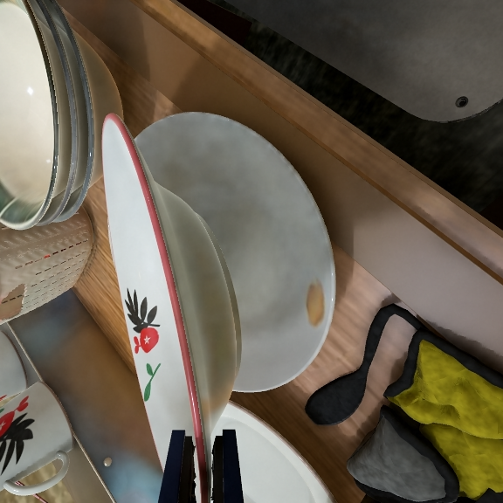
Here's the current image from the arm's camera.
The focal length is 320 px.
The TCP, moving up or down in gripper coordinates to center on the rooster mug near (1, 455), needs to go 7.3in down.
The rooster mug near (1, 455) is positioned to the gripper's left.
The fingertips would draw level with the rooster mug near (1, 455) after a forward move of 5.4in.
